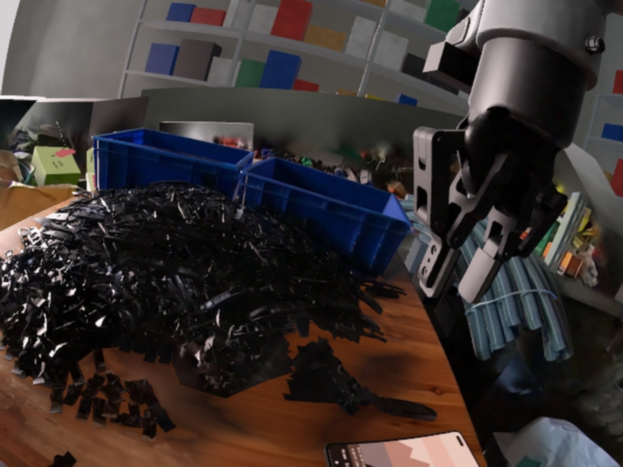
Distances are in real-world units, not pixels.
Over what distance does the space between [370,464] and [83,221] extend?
20.11 inches

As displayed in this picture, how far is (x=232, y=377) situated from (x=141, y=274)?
173 millimetres

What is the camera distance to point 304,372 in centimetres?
31.4

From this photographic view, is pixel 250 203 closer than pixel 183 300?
No

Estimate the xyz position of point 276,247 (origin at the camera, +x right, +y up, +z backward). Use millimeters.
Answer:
(-52, -21, -468)

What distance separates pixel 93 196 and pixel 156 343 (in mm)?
336

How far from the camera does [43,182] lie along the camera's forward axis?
1.046m

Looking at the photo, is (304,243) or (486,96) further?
(304,243)

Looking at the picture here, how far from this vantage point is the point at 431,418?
11.43 inches

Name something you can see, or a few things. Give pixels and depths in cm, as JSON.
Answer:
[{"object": "small dark fragment", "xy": [105, 389], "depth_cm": 21.5}]

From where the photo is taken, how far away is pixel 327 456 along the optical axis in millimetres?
226

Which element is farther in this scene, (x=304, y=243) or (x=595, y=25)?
(x=304, y=243)

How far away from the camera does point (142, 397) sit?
0.752 feet

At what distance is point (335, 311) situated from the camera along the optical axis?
43.2 cm

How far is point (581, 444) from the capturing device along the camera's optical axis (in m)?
0.370

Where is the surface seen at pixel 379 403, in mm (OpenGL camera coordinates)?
(74, -186, -303)

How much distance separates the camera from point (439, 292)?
0.632 ft

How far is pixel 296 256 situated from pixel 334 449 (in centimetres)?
28.2
